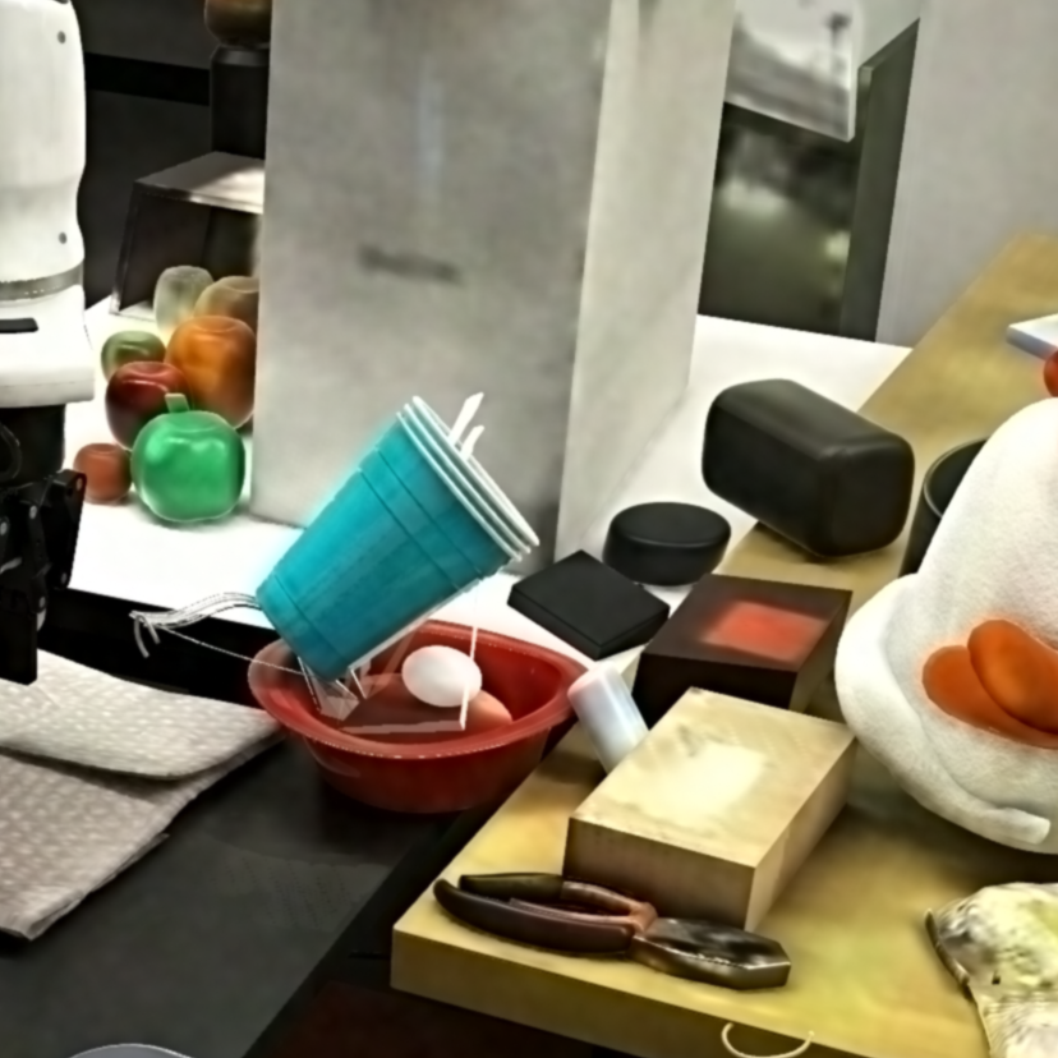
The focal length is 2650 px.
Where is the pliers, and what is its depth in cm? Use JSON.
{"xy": [488, 897], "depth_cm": 118.0}
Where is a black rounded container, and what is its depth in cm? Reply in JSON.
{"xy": [840, 490], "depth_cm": 153.8}
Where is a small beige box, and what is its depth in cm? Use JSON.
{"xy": [763, 782], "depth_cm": 121.1}
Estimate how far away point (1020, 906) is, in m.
1.167
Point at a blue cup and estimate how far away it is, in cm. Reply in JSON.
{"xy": [433, 547], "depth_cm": 127.2}
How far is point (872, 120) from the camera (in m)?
2.986
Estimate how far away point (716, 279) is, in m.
3.087
